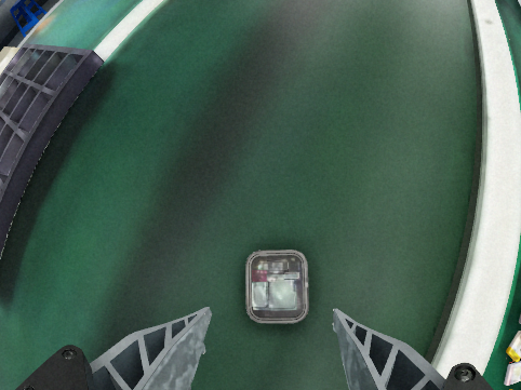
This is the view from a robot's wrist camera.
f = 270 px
With the gripper as reference, pixel <412, 314> sits to the right.
With the gripper as reference, pixel <353, 12> sits to the right.
With the gripper as reference, pixel <257, 211> sits to the left.
Distance from the claw tips to the case at <284, 303> is estimated at 3.6 cm.
Depth-wise, along the approach, pixel <412, 314> lies in front of the fingers by 3.1 cm.
In camera coordinates, pixel <257, 211> has a depth of 16.7 cm.
